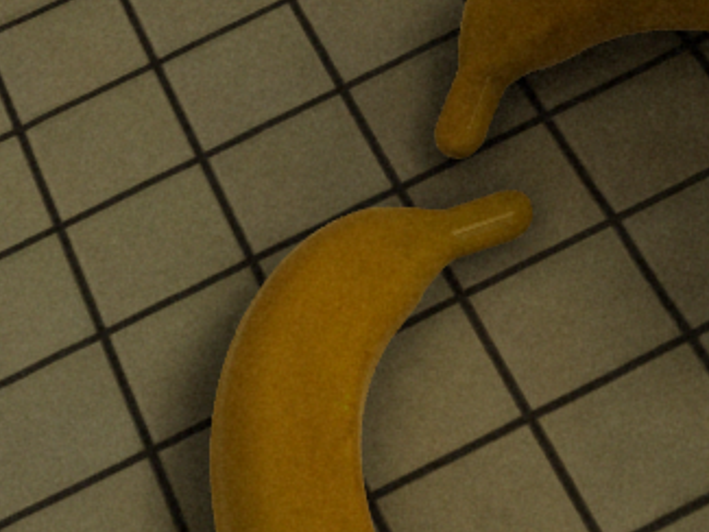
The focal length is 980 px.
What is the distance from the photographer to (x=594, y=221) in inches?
10.74

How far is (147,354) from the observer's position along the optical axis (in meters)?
0.277

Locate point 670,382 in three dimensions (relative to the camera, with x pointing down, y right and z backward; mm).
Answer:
(30, 82, -249)

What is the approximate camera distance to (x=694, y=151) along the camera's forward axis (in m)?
0.278

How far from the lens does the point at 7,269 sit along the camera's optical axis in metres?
0.296

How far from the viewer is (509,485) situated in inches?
9.62

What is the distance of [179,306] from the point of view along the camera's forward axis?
28.2 centimetres

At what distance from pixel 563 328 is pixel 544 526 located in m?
0.054

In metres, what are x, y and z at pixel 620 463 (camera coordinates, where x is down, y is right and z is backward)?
(0.050, 0.068, -0.243)

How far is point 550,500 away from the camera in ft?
0.791

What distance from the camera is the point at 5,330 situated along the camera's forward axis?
0.941 feet

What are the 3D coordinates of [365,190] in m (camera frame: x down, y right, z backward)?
(-0.021, 0.003, -0.289)

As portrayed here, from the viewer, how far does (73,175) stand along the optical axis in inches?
12.09
